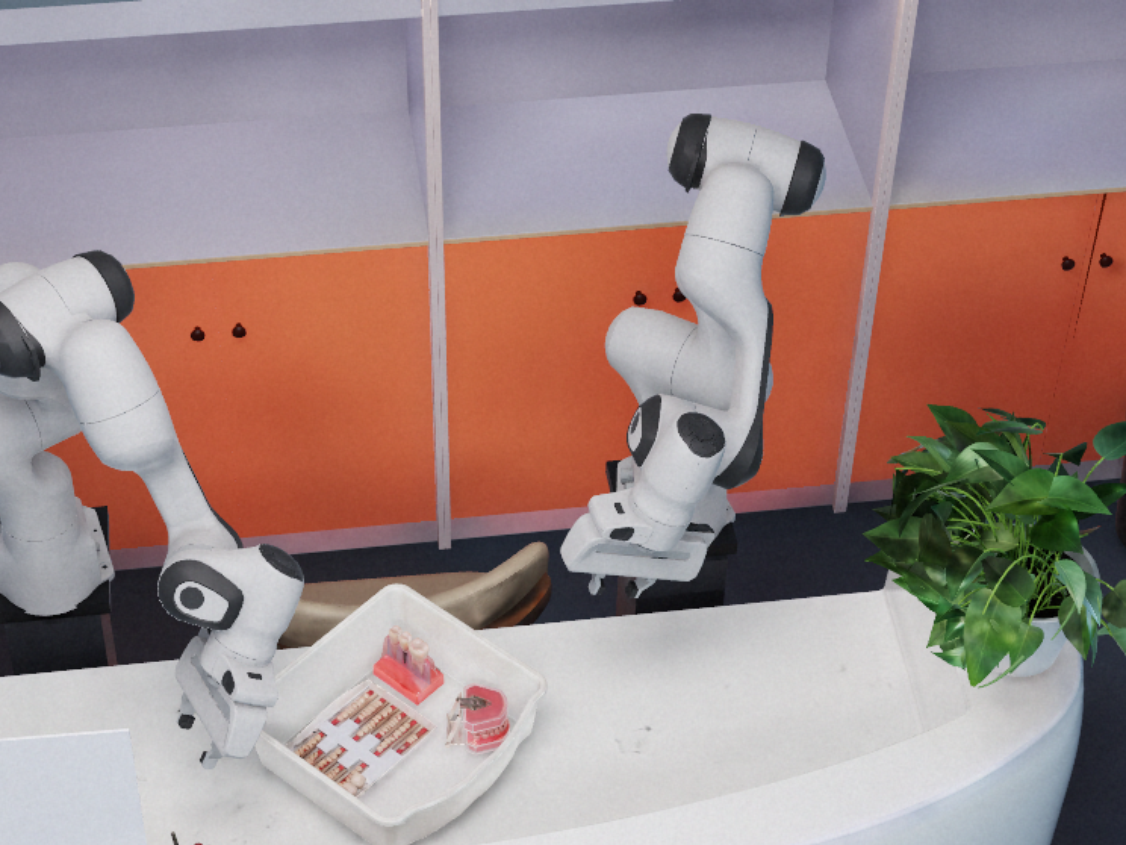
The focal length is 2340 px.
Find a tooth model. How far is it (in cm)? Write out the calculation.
Position in the image: (412, 680)
Edges: (383, 647), (440, 687)
Span in pixels = √((440 - 383)² + (687 - 647)²) = 70 px
Physical span ≈ 10.0 cm
Depth = focal length × physical span / span in pixels = 2340 × 10.0 / 70 = 334.3 cm
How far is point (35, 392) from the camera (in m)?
3.153
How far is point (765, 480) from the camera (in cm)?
465.2
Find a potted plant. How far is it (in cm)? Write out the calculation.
Position in the image: (981, 574)
Edges: (1006, 675), (1017, 418)
Span in pixels = √((1017 - 1006)² + (675 - 418)²) = 257 px
Physical span ≈ 35.8 cm
Depth = focal length × physical span / span in pixels = 2340 × 35.8 / 257 = 326.0 cm
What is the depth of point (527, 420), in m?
4.445
